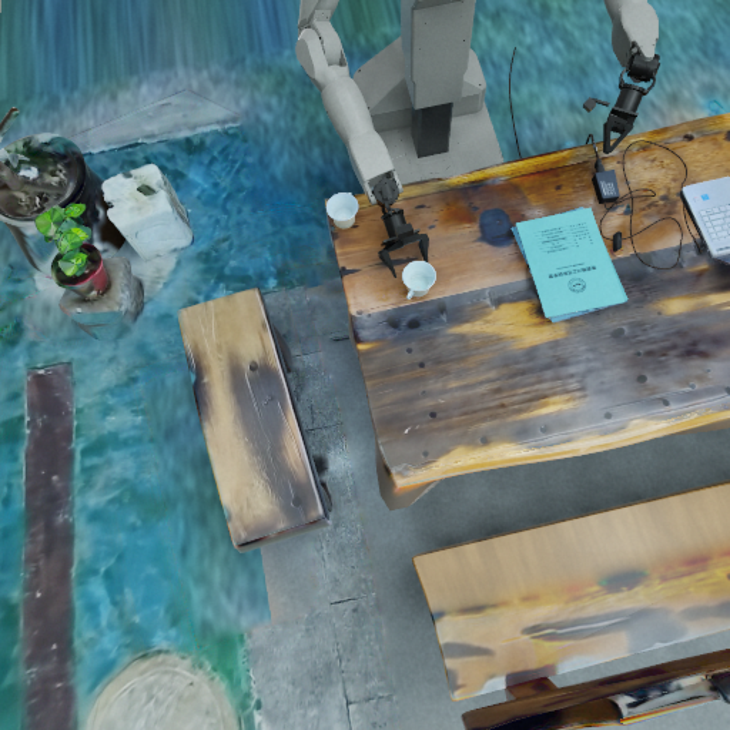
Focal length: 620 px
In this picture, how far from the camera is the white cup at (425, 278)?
168cm
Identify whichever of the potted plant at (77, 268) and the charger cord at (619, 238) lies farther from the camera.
the potted plant
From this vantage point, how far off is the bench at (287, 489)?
184cm
